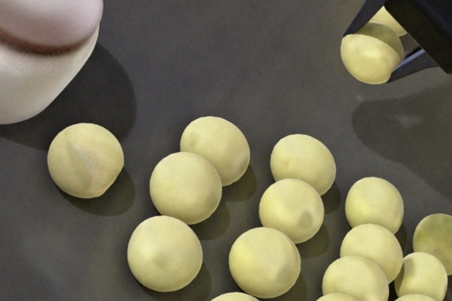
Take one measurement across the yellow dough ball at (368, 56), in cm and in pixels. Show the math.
Real size ≈ 3.1 cm
Edge pixels: (348, 70), (399, 37)
Size in pixels = √((399 - 348)² + (70 - 37)²) = 61 px
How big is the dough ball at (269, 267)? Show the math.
Real size ≈ 3.3 cm
Edge pixels: (239, 237), (290, 288)
Size in pixels = √((290 - 239)² + (288 - 237)²) = 72 px
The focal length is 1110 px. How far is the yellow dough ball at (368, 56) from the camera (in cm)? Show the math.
Depth = focal length × real size / size in pixels = 1110 × 3.1 / 61 = 56.4 cm
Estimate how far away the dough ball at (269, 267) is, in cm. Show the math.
Depth = focal length × real size / size in pixels = 1110 × 3.3 / 72 = 50.9 cm
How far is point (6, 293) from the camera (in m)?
0.436
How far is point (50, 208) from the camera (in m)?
0.469
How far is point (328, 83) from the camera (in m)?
0.625
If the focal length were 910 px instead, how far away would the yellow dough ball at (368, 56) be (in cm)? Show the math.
Depth = focal length × real size / size in pixels = 910 × 3.1 / 61 = 46.2 cm
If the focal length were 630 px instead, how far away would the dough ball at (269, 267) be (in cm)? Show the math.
Depth = focal length × real size / size in pixels = 630 × 3.3 / 72 = 28.9 cm
